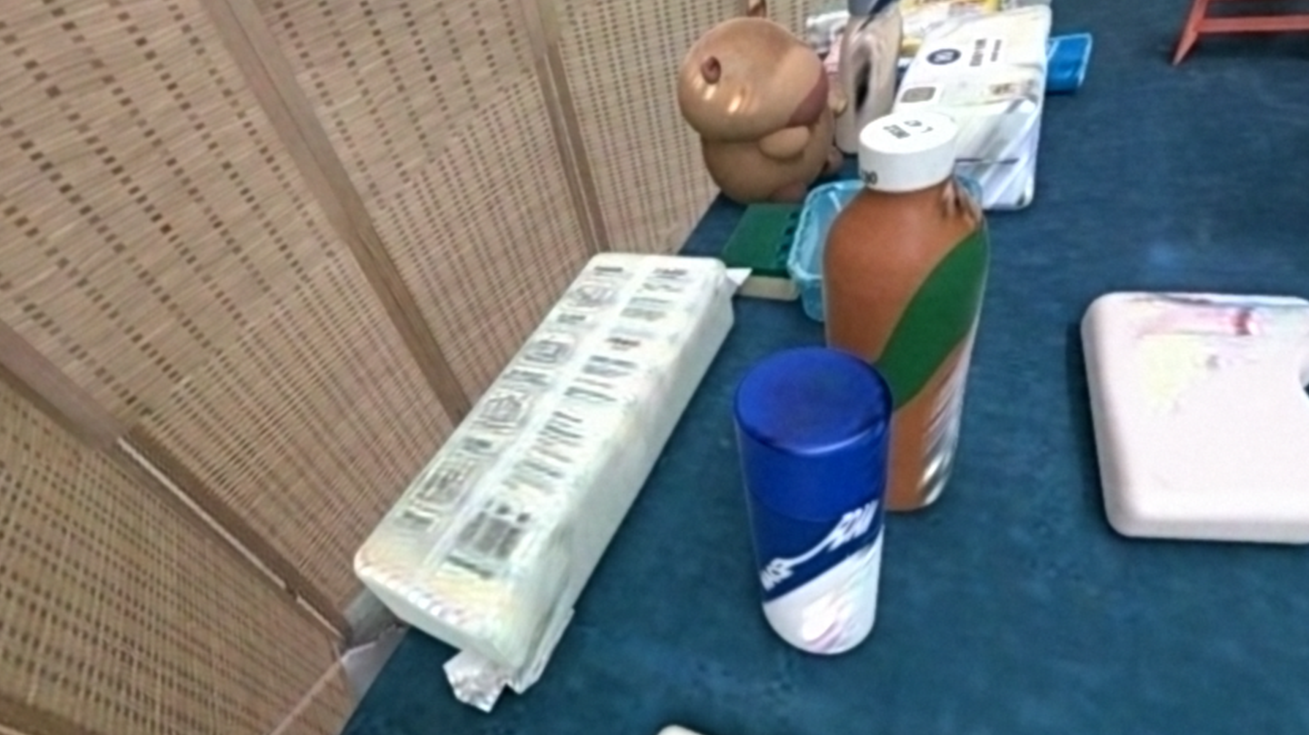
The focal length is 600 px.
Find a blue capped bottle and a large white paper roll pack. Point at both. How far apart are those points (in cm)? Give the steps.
Blue capped bottle: at (795, 568), depth ≈ 24.0 cm
Large white paper roll pack: at (599, 399), depth ≈ 36.0 cm
Offset in the image plane ≈ 9.9 cm
Depth offset = 36.0 − 24.0 = 12.0 cm
Total distance = √(offset in the image plane² + depth offset²) = √(9.9² + 12.0²) = 15.6 cm
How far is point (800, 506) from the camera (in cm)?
21.0
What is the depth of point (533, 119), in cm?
120.8
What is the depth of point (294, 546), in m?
1.11
